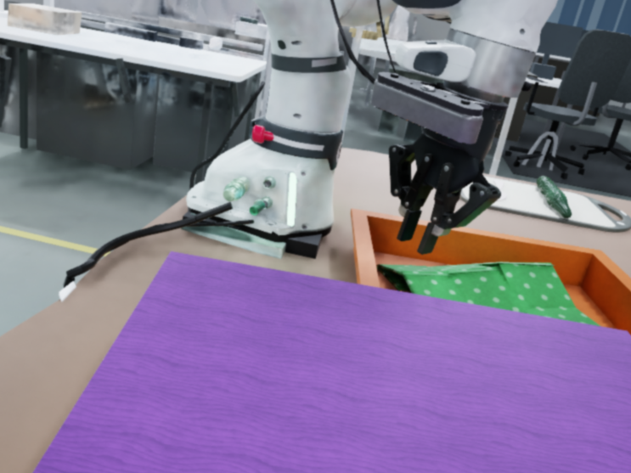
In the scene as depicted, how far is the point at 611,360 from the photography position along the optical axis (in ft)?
1.813

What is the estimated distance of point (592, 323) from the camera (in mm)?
774

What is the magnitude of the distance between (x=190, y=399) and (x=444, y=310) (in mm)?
279

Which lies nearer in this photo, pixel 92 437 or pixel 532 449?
pixel 92 437

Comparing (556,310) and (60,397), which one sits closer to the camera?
(60,397)

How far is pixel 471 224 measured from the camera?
1121mm

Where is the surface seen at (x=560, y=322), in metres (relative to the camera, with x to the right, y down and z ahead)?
(0.236, 0.083, 0.605)

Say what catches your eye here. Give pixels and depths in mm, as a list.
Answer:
- cucumber (551, 189): 1307 mm

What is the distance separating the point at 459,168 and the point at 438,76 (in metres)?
0.101

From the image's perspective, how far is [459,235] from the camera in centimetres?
89.7

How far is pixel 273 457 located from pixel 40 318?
1.156 feet

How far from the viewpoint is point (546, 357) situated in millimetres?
537

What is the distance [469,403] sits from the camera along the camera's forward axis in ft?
1.482

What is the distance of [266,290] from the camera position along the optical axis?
555 mm

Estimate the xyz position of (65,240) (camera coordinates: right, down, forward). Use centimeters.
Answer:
(-99.4, 1.7, 236.5)

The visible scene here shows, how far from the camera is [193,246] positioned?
823 mm

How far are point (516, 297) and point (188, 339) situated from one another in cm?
48.2

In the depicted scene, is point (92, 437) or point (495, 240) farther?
point (495, 240)
